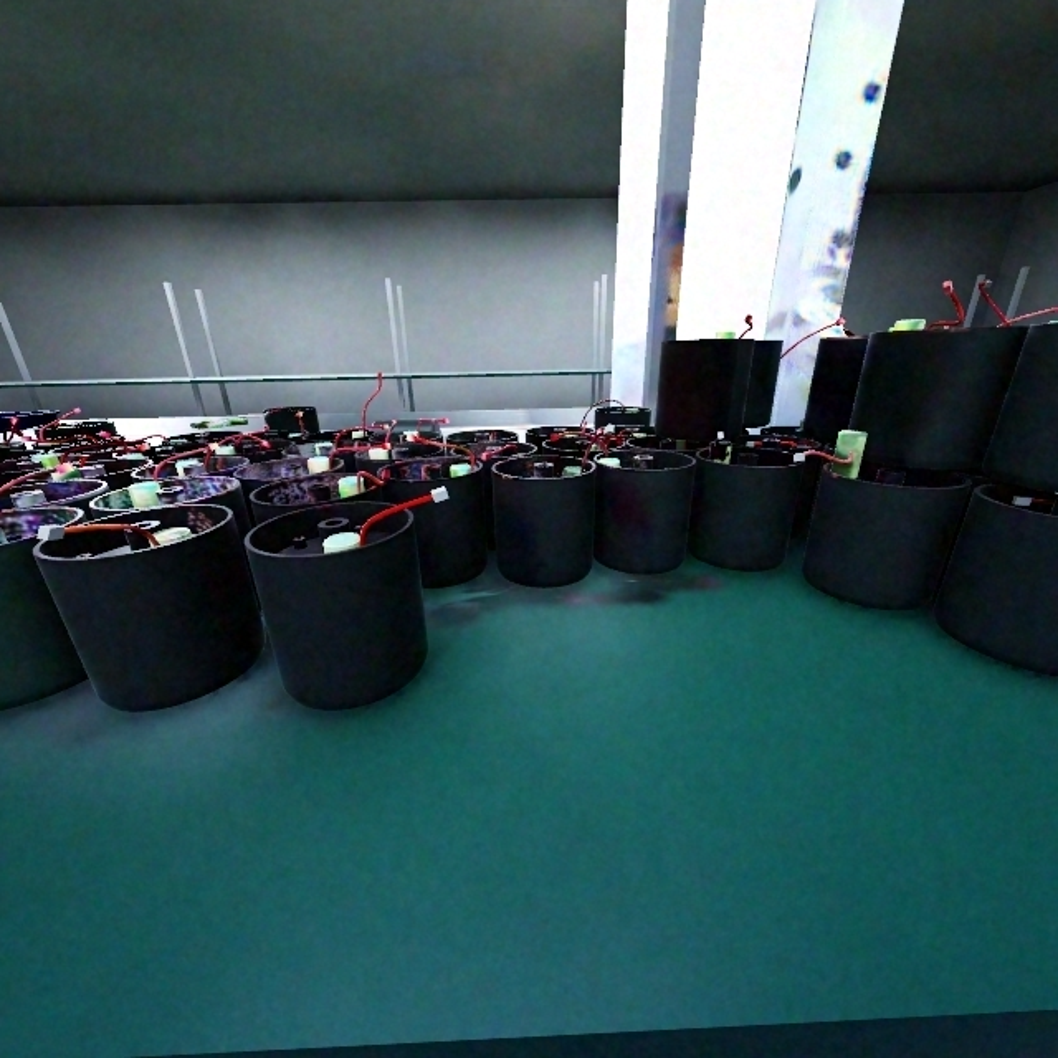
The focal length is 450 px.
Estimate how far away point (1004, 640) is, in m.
0.231
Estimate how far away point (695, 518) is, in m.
0.353
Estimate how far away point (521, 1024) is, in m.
0.112
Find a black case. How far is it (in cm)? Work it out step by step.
Pixel: (690, 390)
Opposite edges: (659, 373), (748, 380)
Span in the image = sqrt((748 - 659)^2 + (380 - 373)^2) = 89 px
Real span: about 7.1 cm
Depth = focal length * real span / span in the image = 450 * 7.1 / 89 = 35.9 cm
